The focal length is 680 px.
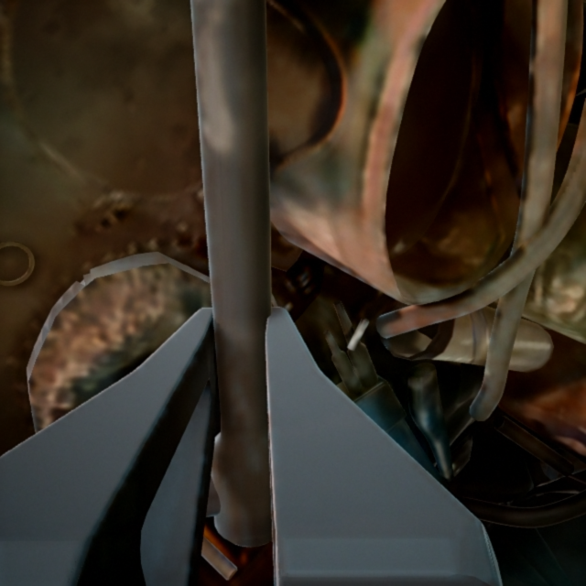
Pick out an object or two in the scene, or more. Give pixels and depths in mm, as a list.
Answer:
- long bent rod (542, 128): 357 mm
- curved rod (491, 287): 414 mm
- dark brown hose (510, 513): 663 mm
- washer (2, 245): 369 mm

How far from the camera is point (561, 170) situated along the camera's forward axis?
453 millimetres

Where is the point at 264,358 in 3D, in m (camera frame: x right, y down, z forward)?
(-0.005, 0.012, 0.127)

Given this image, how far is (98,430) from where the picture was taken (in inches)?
3.18

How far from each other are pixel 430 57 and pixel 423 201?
0.091 metres

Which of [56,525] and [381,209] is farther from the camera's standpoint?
[381,209]

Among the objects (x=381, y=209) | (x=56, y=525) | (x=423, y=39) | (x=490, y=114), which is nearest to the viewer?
(x=56, y=525)

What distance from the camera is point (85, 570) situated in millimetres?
60

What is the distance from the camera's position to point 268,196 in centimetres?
11.6

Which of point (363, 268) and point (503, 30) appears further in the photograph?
point (503, 30)

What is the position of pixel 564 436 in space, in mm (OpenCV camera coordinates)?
(249, 131, 628)

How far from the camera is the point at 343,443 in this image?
7.8cm

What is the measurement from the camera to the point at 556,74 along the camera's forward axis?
1.119 feet

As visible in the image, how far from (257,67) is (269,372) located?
0.153 feet

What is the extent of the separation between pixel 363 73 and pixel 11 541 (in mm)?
293

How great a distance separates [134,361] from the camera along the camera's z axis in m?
0.374

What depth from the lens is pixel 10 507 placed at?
6.5cm

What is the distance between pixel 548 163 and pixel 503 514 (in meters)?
0.418
